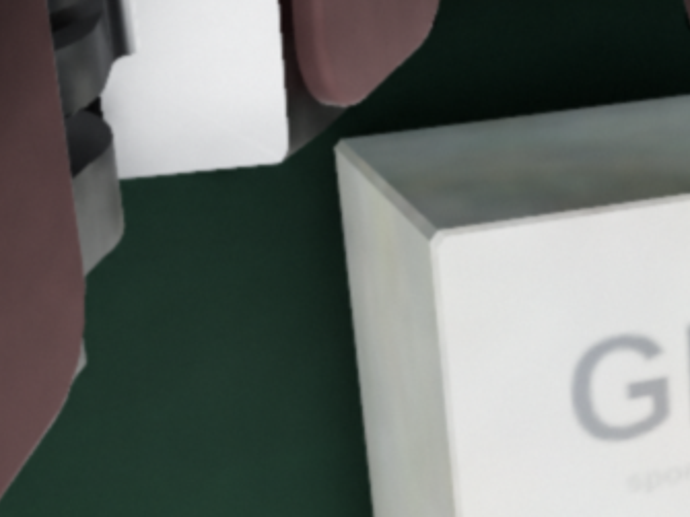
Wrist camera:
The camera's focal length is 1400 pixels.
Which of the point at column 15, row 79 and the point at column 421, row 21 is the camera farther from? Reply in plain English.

Of the point at column 15, row 79 and the point at column 421, row 21, the one farther from the camera is the point at column 421, row 21.

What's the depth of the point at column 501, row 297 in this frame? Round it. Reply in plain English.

The point at column 501, row 297 appears at a camera distance of 0.14 m.

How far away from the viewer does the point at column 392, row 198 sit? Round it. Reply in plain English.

The point at column 392, row 198 appears at a camera distance of 0.16 m.

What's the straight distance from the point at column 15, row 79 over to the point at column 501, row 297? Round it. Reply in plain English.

The distance separating the point at column 15, row 79 and the point at column 501, row 297 is roughly 0.08 m.

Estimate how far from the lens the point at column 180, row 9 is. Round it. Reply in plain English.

The depth of the point at column 180, row 9 is 0.11 m.

